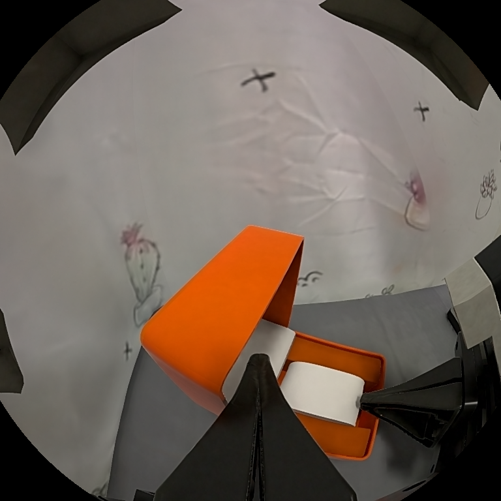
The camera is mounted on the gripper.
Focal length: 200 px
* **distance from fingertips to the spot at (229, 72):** 18.4 cm
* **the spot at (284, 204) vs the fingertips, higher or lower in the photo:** higher
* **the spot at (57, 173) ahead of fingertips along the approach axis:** 2.1 cm
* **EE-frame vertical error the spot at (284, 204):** up 5.8 cm
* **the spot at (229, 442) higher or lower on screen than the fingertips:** lower
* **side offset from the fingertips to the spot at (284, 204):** right 2.0 cm
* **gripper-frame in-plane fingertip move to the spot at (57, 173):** left 12.4 cm and up 9.9 cm
